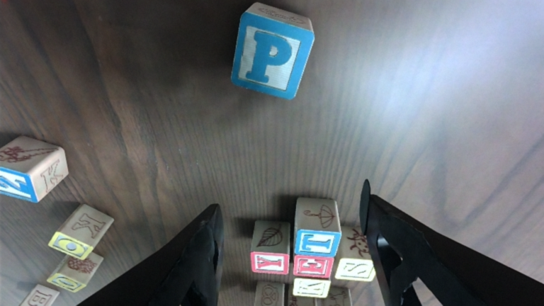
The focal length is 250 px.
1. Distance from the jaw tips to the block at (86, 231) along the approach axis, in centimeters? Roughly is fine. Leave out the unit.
8
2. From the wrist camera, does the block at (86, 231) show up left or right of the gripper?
left
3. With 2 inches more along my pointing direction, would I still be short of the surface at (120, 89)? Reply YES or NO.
YES
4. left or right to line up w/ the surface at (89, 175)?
left
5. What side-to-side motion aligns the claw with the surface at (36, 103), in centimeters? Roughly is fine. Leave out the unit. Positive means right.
-16
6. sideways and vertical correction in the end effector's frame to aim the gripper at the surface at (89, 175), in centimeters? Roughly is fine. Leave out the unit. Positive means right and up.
(-15, -4)
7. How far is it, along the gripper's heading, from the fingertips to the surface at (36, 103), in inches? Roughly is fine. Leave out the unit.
3
